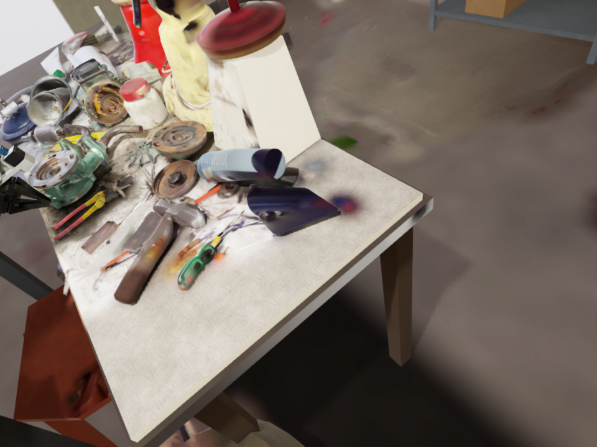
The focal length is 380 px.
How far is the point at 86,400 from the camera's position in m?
0.843

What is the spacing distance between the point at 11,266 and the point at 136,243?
0.656m

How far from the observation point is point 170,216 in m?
0.700

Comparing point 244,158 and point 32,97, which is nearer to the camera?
point 244,158

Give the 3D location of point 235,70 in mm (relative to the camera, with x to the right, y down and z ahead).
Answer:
(-112, -264, 642)

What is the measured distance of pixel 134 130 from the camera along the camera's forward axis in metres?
0.921

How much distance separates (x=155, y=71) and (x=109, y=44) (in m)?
0.757

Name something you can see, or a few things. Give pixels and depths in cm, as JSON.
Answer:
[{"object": "hammer", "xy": [146, 258], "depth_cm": 64.1}, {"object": "green pump housing", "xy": [68, 174], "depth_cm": 80.2}, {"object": "blue gas canister", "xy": [227, 163], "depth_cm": 68.6}, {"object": "pliers", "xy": [102, 199], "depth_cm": 80.2}, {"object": "rusty round cover", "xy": [181, 182], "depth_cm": 79.2}]

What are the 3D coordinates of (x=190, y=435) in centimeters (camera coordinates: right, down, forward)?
(-22.8, 44.0, 76.7)

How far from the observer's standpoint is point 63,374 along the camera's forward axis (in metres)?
0.900

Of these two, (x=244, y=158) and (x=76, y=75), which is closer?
(x=244, y=158)

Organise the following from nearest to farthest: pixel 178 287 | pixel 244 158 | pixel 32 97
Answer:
pixel 178 287 → pixel 244 158 → pixel 32 97

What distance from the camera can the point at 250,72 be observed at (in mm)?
653

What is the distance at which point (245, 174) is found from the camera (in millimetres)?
669

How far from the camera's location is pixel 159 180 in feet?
2.692

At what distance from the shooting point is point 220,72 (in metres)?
0.688

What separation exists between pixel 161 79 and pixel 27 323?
823 mm

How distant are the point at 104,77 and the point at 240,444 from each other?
938mm
